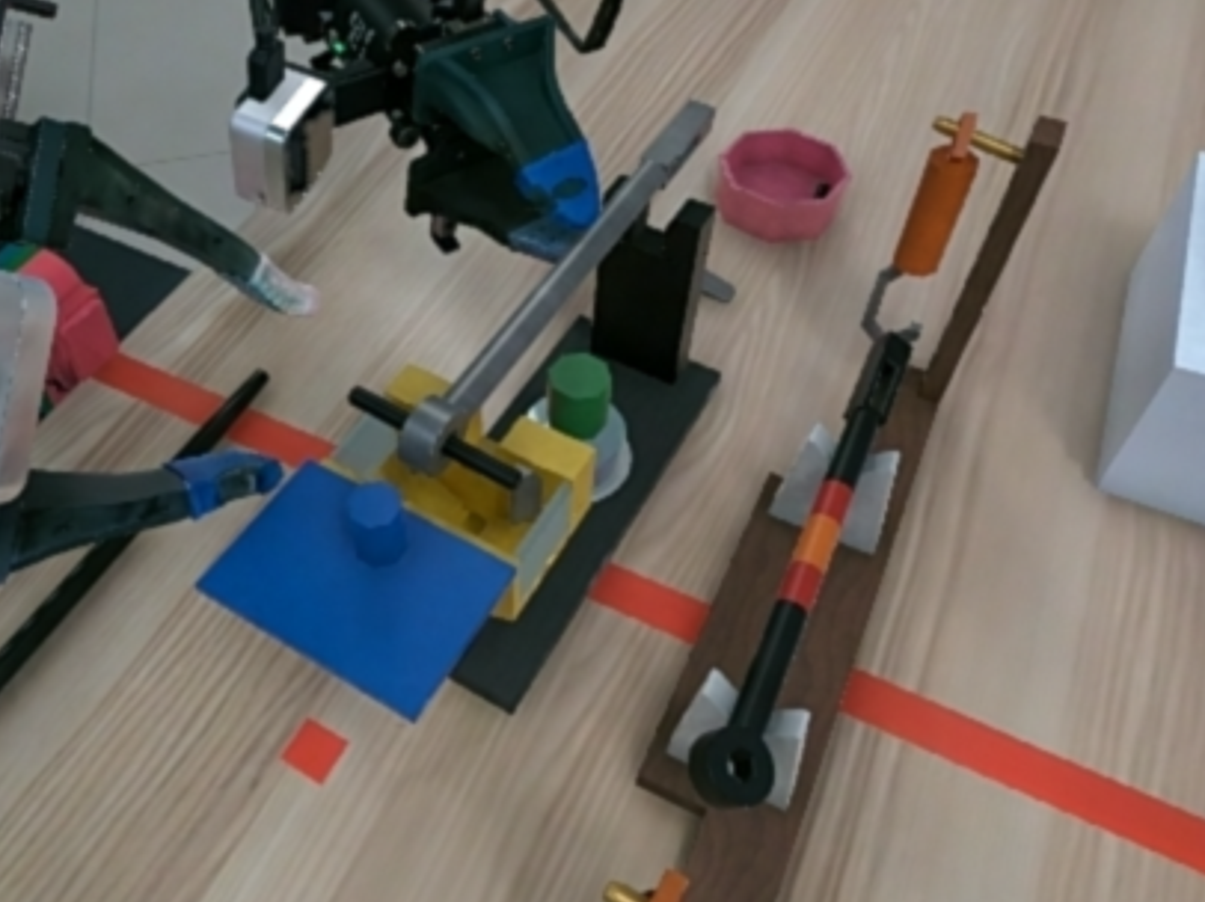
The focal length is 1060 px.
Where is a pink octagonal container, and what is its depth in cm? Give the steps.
Location: (746, 179)
Edges: (718, 160), (842, 210)
Span in the image = sqrt((842 - 718)**2 + (210 - 160)**2) = 134 px
Actual span ~ 7.2 cm
Depth = focal length * actual span / span in the image = 1060 * 7.2 / 134 = 57.0 cm
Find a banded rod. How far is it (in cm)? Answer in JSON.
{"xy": [835, 505], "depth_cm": 38.5}
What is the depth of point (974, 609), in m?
0.427
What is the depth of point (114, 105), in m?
1.943
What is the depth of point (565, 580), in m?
0.431
